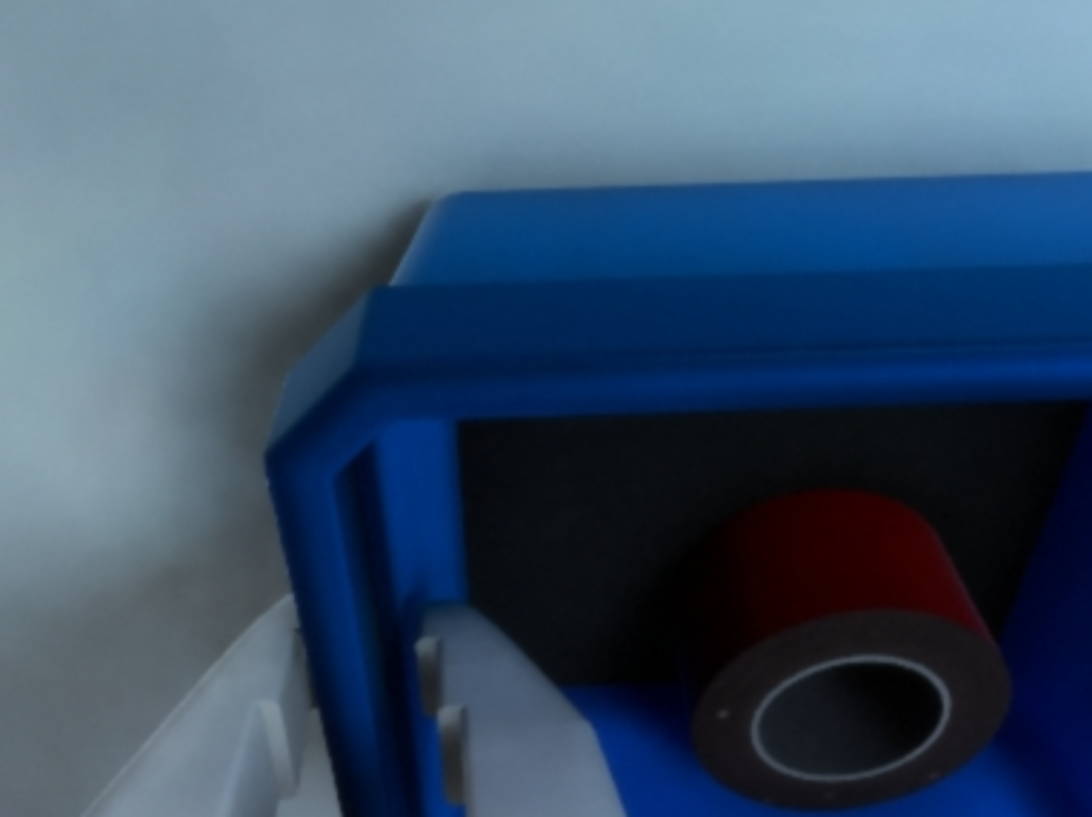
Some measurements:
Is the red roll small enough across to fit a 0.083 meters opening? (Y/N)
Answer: Y
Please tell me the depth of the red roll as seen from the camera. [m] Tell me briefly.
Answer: Approximately 0.159 meters.
